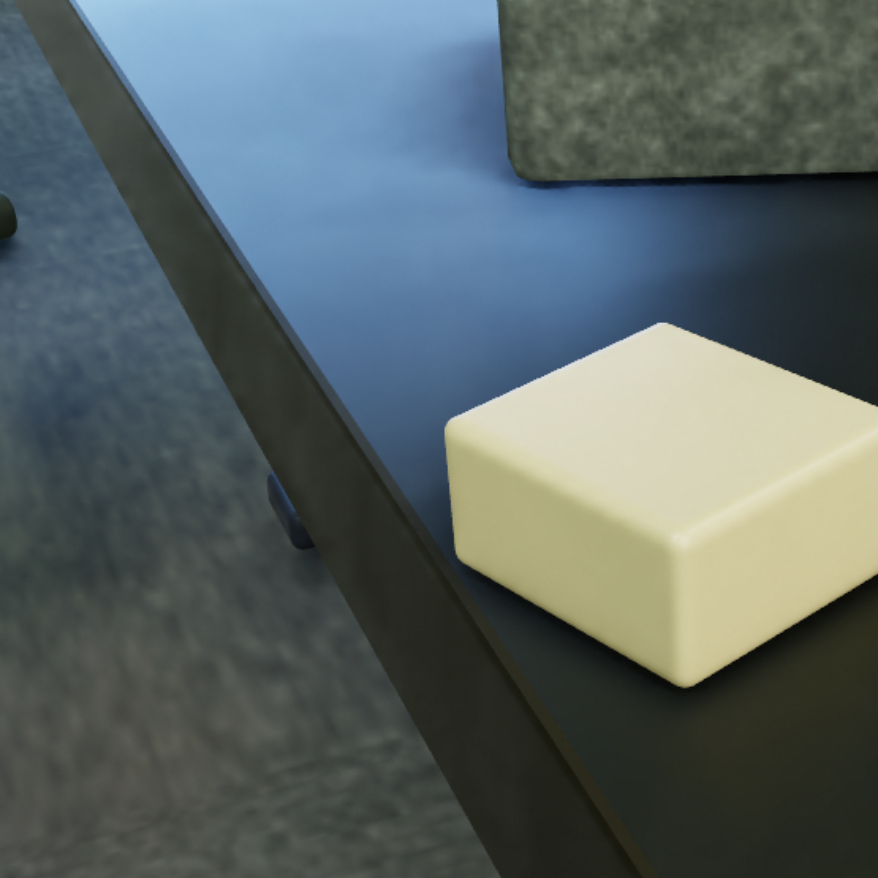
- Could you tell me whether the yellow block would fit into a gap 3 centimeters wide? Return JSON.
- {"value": false}
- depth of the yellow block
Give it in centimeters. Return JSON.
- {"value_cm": 17.2}
